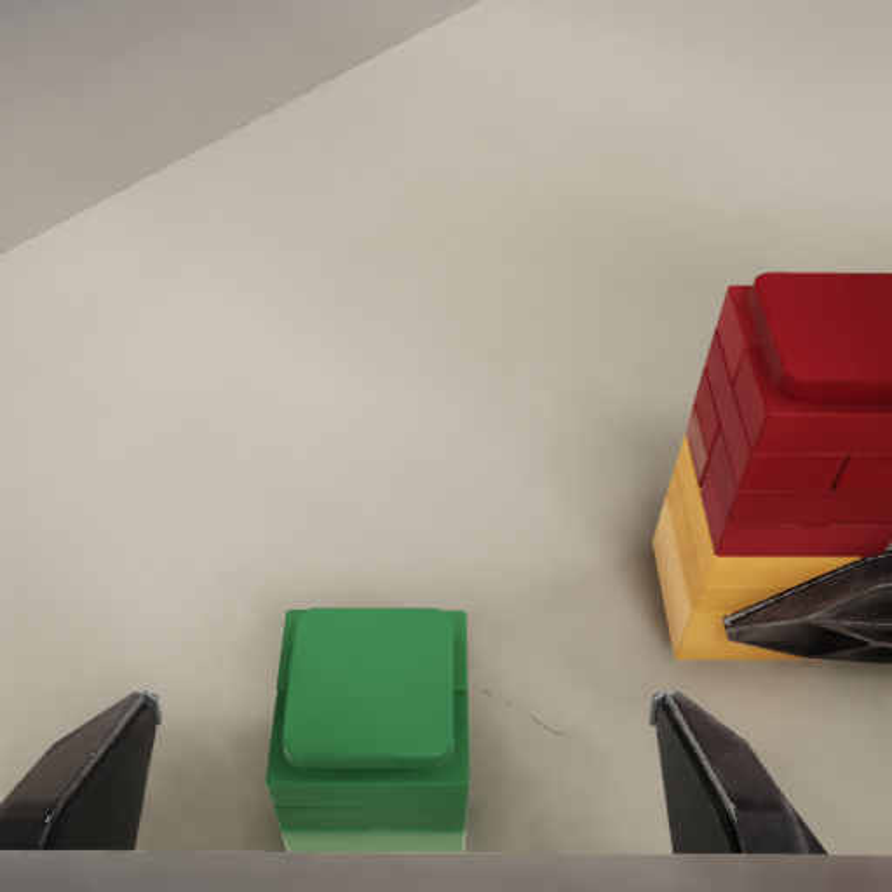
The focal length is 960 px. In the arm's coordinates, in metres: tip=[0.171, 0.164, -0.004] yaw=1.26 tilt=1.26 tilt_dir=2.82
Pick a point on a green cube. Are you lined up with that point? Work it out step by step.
Green cube: pixel (335, 755)
Spot straight below the gripper: (425, 876)
Error right in the picture ≈ -0.014 m
Error up in the picture ≈ 0.004 m
Picture right, in the arm's axes = (cos(yaw), sin(yaw)) = (cos(1.26), sin(1.26)) = (0.306, 0.952)
Picture up, in the arm's axes = (-sin(yaw), cos(yaw)) = (-0.952, 0.306)
Move = error right × picture right + error up × picture up = -0.014 × (0.306, 0.952) + 0.004 × (-0.952, 0.306) = (-0.008, -0.012) m
New position = tip + move = (0.171, 0.164) + (-0.008, -0.012) = (0.163, 0.152) m
Length of the move = √((-0.008)² + (-0.012)²) = 0.014 m
Lined up (within 0.02 m)? 0.014 < 0.02, so yes
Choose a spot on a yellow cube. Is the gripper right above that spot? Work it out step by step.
Yellow cube: pixel (716, 582)
Spot straight below the gripper: (425, 876)
Error right in the picture ≈ 0.055 m
Error up in the picture ≈ 0.044 m
Picture right, in the arm's axes = (cos(yaw), sin(yaw)) = (cos(1.26), sin(1.26)) = (0.306, 0.952)
Picture up, in the arm's axes = (-sin(yaw), cos(yaw)) = (-0.952, 0.306)
Move = error right × picture right + error up × picture up = 0.055 × (0.306, 0.952) + 0.044 × (-0.952, 0.306) = (-0.025, 0.066) m
New position = tip + move = (0.171, 0.164) + (-0.025, 0.066) = (0.146, 0.230) m
Length of the move = √((-0.025)² + 0.066²) = 0.071 m
Lined up (within 0.02 m)? 0.071 ≥ 0.02, so no
